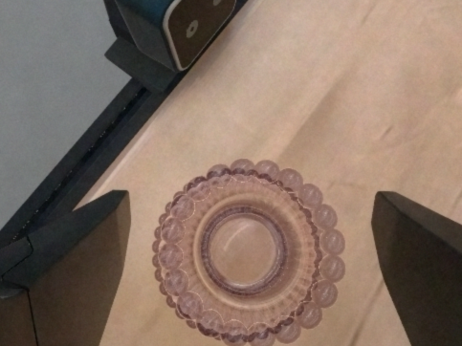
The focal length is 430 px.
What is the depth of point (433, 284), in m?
0.082
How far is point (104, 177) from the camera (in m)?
0.191
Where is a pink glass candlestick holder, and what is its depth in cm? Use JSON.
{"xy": [253, 276], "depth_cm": 11.3}
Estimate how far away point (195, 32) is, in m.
0.176
